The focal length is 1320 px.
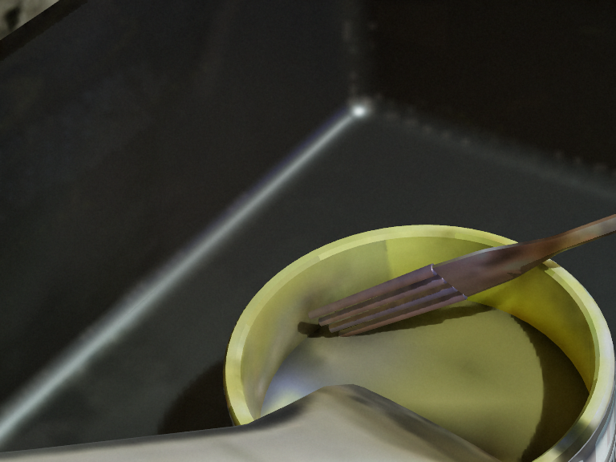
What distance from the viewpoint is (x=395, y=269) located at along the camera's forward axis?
35.2 centimetres

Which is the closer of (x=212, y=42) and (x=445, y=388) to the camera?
(x=445, y=388)

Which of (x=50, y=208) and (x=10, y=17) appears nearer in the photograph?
(x=10, y=17)

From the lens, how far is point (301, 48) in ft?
1.55

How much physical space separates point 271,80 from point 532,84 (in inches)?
3.57

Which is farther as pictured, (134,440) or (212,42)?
(212,42)

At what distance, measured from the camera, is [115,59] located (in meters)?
0.40

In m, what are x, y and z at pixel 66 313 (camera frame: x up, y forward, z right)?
(-0.026, 0.418, -0.076)

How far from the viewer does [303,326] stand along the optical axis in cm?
34.9

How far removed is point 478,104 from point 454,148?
20 mm

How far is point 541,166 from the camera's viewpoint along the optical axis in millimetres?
470

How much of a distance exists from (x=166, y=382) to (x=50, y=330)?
0.130ft

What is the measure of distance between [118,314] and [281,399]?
11.5 cm

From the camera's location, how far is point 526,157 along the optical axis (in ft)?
1.55

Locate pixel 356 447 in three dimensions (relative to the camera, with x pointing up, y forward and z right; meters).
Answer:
(-0.046, 0.283, 0.010)

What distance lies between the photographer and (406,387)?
0.34 m

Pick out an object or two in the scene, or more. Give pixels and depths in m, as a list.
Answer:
- fork (508, 258): 0.317 m

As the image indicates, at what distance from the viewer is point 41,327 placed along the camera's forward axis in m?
0.41
